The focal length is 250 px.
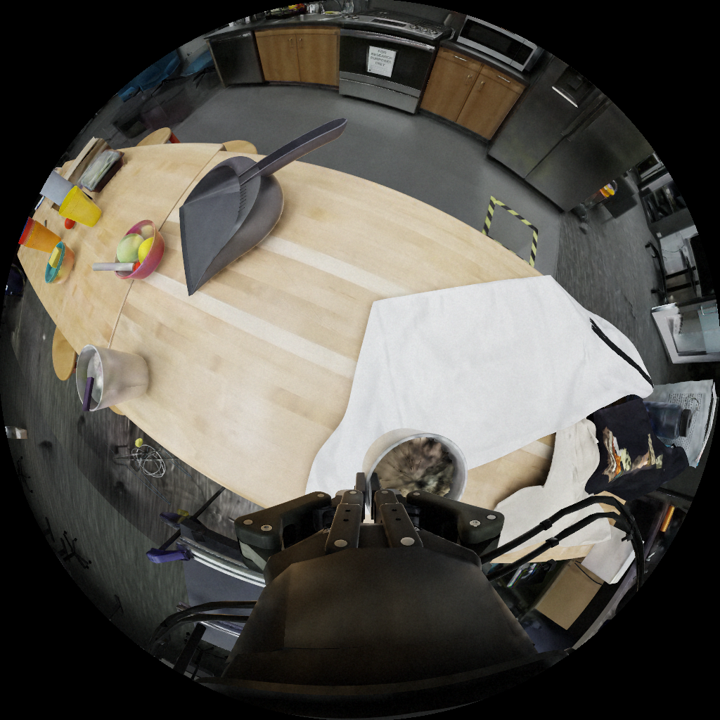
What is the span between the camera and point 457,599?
0.03 meters

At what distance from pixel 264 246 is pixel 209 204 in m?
0.17

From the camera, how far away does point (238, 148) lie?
678 millimetres

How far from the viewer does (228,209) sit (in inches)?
13.78

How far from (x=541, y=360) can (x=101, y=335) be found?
88.8cm

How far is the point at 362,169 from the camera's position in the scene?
1407 mm

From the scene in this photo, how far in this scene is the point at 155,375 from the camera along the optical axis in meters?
0.34

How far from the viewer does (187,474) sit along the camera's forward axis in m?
1.25

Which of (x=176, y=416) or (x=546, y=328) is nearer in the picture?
(x=176, y=416)

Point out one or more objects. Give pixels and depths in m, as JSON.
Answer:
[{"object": "grey dustpan", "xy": [218, 237], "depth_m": 0.347}, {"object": "black patterned cloth", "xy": [617, 463], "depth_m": 0.273}, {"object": "cup", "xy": [119, 383], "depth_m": 0.248}]

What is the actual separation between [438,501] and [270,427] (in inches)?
11.47

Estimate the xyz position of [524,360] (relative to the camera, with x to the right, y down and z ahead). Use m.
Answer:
(0.285, 0.001, 0.368)

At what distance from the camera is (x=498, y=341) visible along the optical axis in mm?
367

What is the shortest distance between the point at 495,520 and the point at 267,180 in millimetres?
442

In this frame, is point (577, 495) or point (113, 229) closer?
point (577, 495)

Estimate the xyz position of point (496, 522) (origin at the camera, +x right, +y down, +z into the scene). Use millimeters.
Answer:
(61, 73, 83)

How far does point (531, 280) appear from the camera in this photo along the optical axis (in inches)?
14.70

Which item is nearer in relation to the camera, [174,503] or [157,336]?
[157,336]
